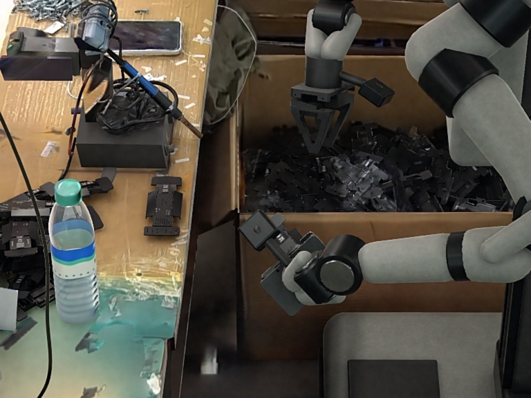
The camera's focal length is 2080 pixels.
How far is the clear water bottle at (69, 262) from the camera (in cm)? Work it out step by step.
Real span ≈ 5.6 cm
Endpoints: (52, 264), (96, 260)
Apparent span = √((96 − 52)² + (264 − 260)²) = 44 px
Depth = focal length × real span / apparent span = 2080 × 5.6 / 44 = 264.7 cm
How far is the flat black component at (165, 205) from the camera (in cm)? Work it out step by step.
Real span ≈ 5.0 cm
Endpoints: (146, 204), (181, 207)
Apparent span = √((181 − 146)² + (207 − 204)²) = 35 px
Depth = focal length × real span / apparent span = 2080 × 5.0 / 35 = 297.1 cm
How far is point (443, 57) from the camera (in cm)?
262.8
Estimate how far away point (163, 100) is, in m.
2.986
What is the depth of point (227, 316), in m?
3.813
